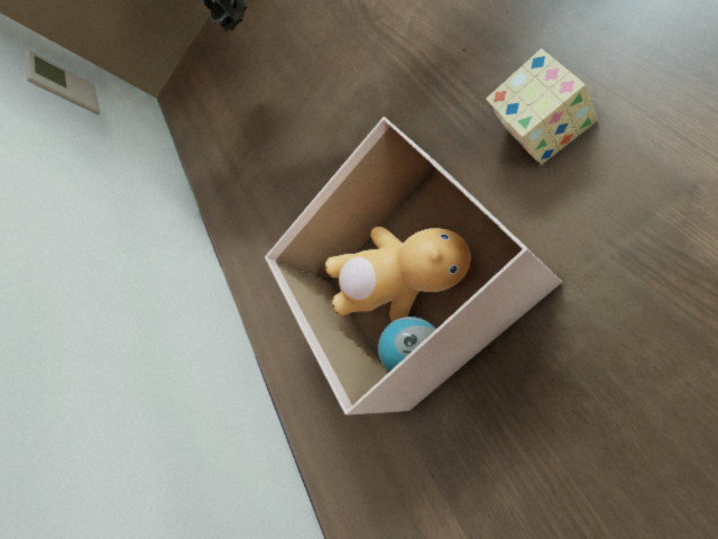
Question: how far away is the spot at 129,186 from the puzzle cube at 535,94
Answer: 562 mm.

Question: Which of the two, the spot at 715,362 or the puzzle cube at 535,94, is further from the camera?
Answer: The puzzle cube at 535,94.

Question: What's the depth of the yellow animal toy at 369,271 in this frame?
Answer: 393 mm.

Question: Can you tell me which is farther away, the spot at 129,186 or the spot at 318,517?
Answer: The spot at 129,186.

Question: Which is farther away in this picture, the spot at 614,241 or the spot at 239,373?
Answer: The spot at 239,373.

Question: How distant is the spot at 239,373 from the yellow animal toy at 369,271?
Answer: 236 mm.

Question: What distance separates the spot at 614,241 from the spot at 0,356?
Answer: 496 mm.

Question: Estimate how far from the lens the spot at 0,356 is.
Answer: 334 mm.

